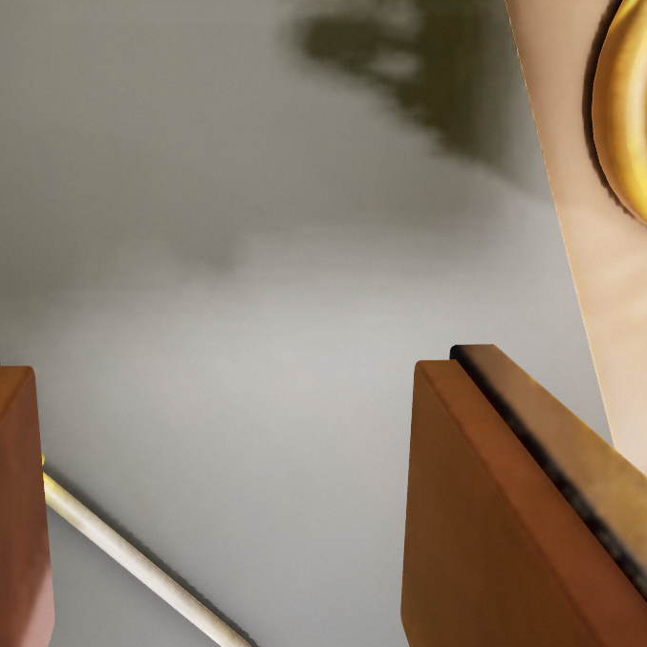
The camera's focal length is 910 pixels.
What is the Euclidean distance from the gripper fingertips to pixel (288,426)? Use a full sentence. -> Distance from the claw tips to pixel (288,426) is estimated at 9.1 cm.
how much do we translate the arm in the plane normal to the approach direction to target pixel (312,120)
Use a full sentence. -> Pointing the fingers straight at pixel (312,120) calls for a shift of 1.4 cm to the right and 2.4 cm up.
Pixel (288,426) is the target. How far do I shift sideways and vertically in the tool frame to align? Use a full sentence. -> Move the gripper 1.2 cm to the right and 2.9 cm down.
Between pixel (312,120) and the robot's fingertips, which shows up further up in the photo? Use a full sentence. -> Pixel (312,120) is further up in the photo.
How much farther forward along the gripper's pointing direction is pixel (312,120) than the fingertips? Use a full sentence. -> Counting only the direction the gripper points, pixel (312,120) is ahead of the jaw tips by 8.1 cm.
